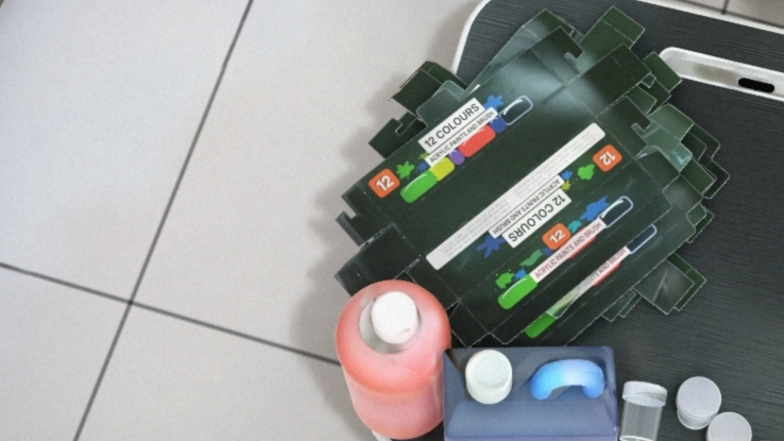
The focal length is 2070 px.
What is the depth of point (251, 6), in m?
1.807
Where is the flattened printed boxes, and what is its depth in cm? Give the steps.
Pixel: (539, 211)
Edges: (407, 271), (650, 71)
Size in the image = √((650 − 407)² + (271 − 71)²) = 315 px
Actual size ≈ 22.8 cm
Distance from the camera = focal length × actual size ÷ size in the image = 2070 × 22.8 ÷ 315 = 149.8 cm
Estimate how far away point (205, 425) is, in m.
1.655
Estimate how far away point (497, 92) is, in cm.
147.9
